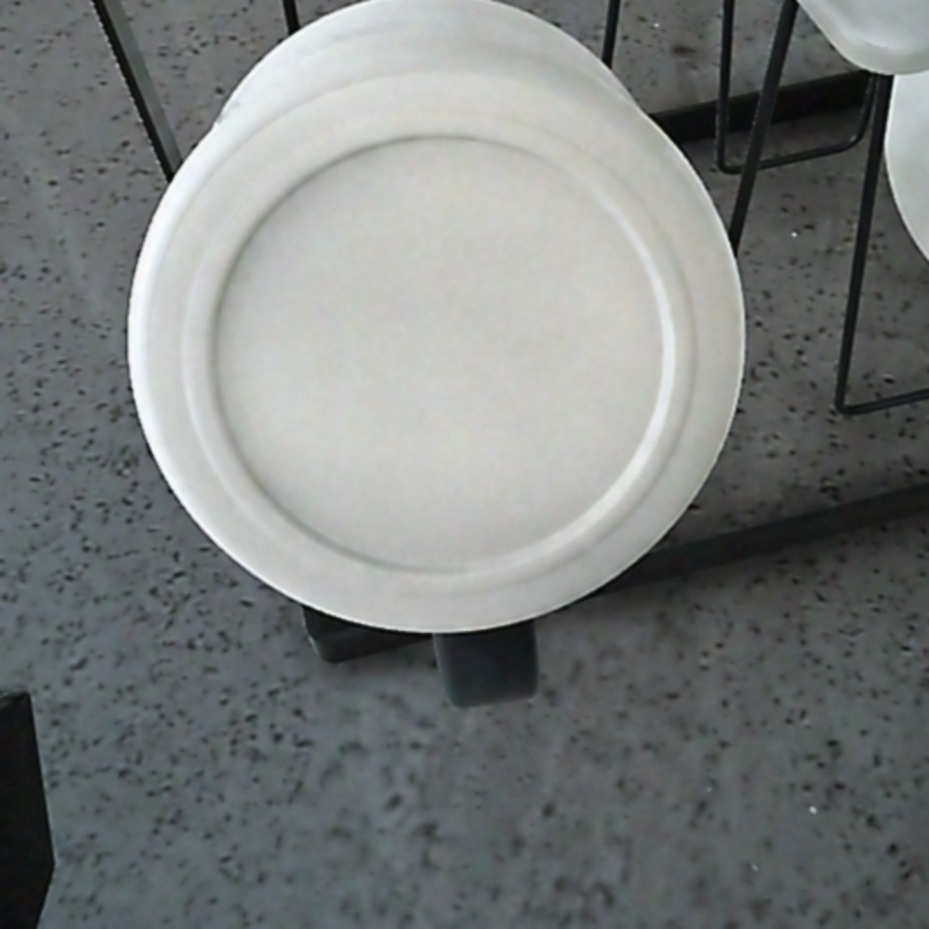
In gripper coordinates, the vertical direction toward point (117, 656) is down.
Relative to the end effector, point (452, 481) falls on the left.
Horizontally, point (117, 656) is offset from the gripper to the left.
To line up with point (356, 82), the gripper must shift left.
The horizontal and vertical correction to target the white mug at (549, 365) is 4mm left and 9mm up.
